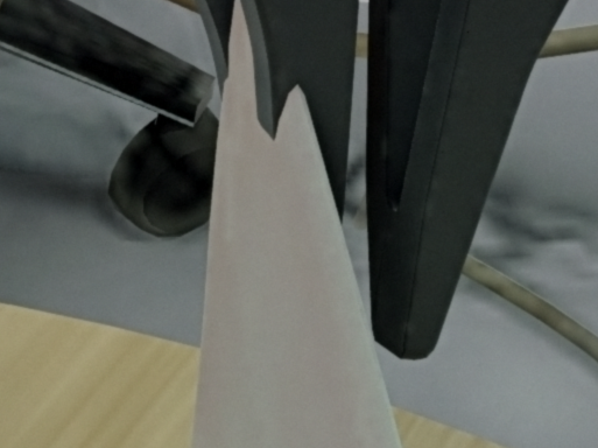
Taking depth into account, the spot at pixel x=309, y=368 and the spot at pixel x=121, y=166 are 1.282 m apart.
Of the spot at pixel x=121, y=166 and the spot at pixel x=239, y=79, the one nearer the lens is the spot at pixel x=239, y=79.
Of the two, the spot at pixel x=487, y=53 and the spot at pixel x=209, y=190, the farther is the spot at pixel x=209, y=190.
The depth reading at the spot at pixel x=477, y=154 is 0.236 m.
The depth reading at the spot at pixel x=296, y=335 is 0.226 m.
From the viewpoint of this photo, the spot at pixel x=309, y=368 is 0.221 m away.
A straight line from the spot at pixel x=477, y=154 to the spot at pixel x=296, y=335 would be 0.026 m long.
